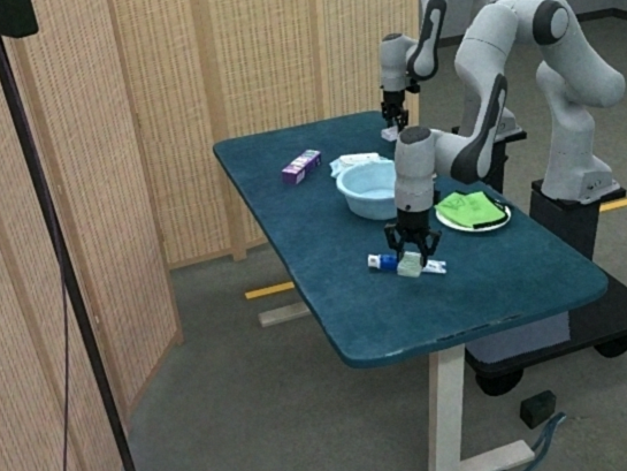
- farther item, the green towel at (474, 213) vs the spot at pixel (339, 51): the spot at pixel (339, 51)
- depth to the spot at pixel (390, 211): 1.98 metres
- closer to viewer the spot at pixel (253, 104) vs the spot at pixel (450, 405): the spot at pixel (450, 405)
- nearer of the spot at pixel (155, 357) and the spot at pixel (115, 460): the spot at pixel (115, 460)
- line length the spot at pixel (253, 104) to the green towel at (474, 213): 1.35 metres
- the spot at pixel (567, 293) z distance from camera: 1.63 metres
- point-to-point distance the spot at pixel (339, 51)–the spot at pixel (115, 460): 1.93 metres
